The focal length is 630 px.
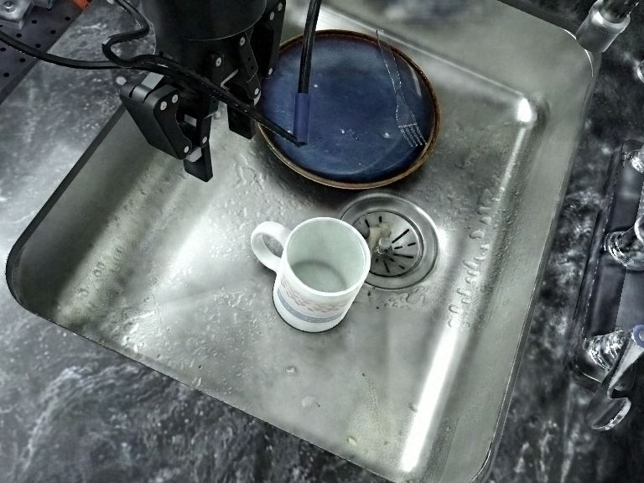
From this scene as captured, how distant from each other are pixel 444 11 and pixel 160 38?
47.6cm

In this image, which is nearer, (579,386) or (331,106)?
(579,386)

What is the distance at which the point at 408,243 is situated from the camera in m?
0.719

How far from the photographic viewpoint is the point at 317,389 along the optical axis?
0.609 metres

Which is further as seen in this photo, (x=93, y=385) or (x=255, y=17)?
(x=93, y=385)

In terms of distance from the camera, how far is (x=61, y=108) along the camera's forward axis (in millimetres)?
539

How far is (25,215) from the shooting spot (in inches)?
19.32

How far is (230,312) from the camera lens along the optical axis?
0.629 metres

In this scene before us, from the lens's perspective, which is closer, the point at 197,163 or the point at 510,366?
the point at 197,163

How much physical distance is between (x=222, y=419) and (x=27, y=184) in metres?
0.245

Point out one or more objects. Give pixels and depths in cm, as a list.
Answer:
- clear fork (408, 117): 75.1 cm
- faucet handle (610, 409): 39.0 cm
- white mug (319, 288): 56.0 cm

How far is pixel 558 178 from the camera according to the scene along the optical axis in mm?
626

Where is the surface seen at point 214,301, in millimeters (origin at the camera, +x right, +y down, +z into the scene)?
(-108, 60, 631)

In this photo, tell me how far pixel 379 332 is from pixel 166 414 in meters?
0.266

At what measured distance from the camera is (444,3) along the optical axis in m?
0.737

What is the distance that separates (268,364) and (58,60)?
1.218 ft

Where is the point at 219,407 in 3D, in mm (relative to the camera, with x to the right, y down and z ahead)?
(-74, 119, 449)

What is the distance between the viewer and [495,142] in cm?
77.9
